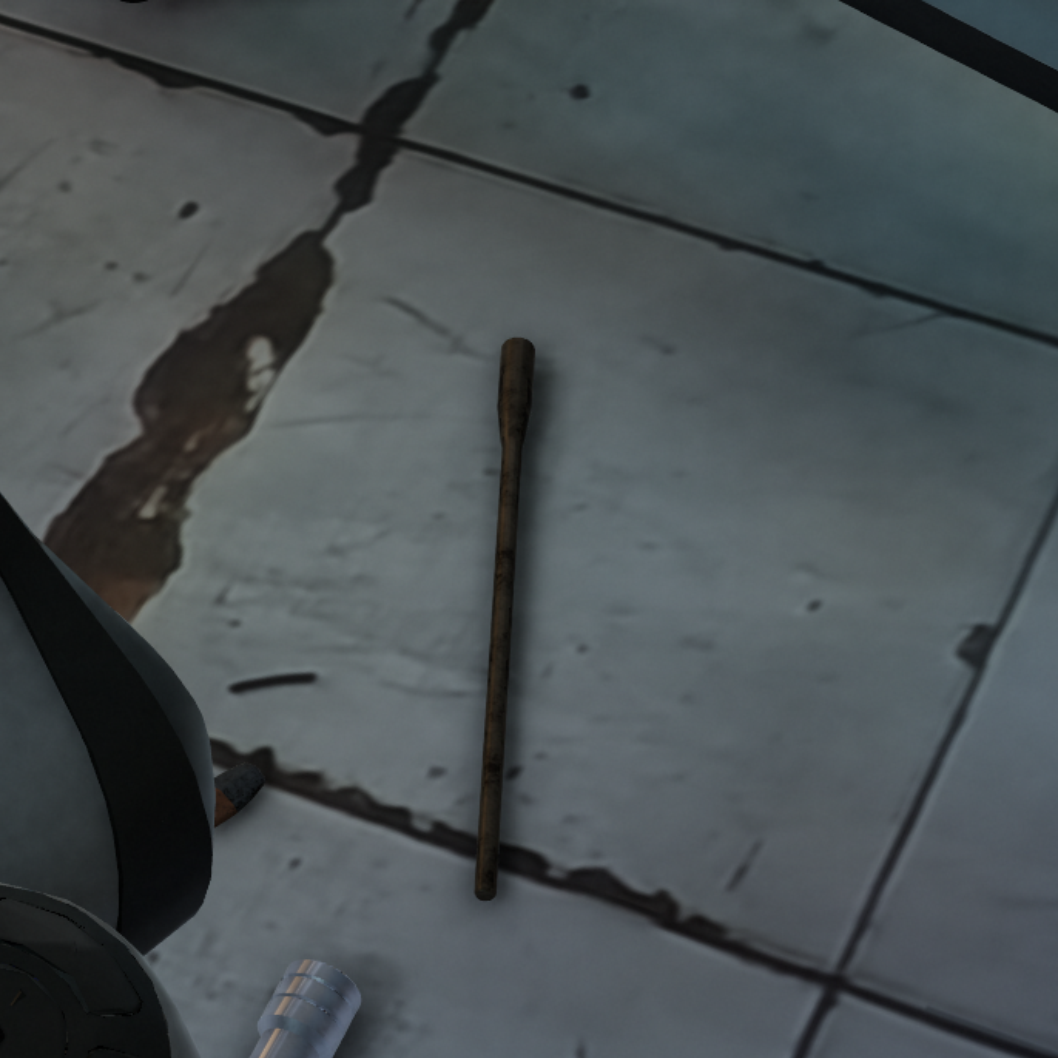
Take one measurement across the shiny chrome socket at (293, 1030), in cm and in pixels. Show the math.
Actual size ≈ 2.6 cm
Edges: (262, 1014), (334, 1053)
Apparent size = sqrt((334 - 262)^2 + (1053 - 1014)^2) = 82 px
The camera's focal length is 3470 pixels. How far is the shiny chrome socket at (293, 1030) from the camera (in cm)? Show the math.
Depth = focal length * actual size / apparent size = 3470 * 2.6 / 82 = 110.0 cm
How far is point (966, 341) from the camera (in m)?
1.290
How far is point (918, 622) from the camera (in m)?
1.208
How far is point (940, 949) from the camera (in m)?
1.124
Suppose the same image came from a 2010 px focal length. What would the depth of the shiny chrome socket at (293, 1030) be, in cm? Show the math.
Depth = focal length * actual size / apparent size = 2010 * 2.6 / 82 = 63.7 cm
